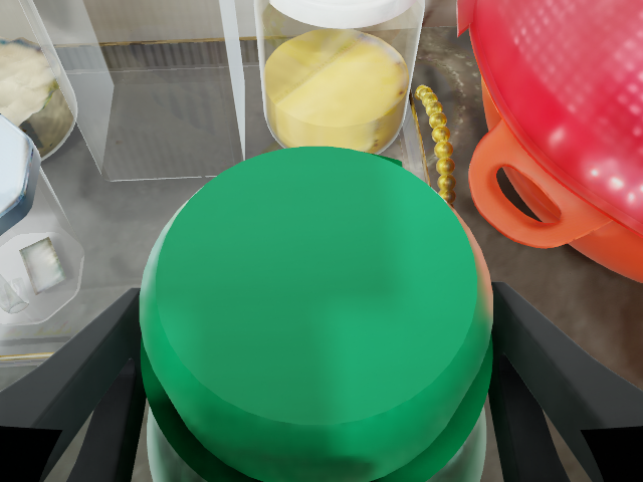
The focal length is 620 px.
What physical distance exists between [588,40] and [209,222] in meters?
0.24

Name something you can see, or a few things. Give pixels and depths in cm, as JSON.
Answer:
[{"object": "orange bowl", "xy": [545, 202], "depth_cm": 34.0}]

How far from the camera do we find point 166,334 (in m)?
0.10

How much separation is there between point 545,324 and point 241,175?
0.06 metres

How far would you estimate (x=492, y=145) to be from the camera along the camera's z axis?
1.048 ft

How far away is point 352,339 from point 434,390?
0.046ft

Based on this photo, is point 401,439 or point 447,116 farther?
point 447,116

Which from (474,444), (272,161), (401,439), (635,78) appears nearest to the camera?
(401,439)

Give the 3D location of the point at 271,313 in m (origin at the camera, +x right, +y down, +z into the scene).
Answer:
(-0.008, 0.011, 0.097)

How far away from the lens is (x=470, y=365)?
9.7 centimetres

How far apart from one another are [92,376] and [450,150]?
292 mm

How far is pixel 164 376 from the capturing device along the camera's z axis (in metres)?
0.10

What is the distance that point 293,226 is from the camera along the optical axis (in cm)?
10.6

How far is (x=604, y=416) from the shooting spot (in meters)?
0.08

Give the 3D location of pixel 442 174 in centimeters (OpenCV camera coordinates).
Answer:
(7.0, -3.9, 36.2)

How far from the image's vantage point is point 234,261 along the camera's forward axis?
102 millimetres

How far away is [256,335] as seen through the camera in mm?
95

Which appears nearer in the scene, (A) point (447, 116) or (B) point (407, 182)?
(B) point (407, 182)
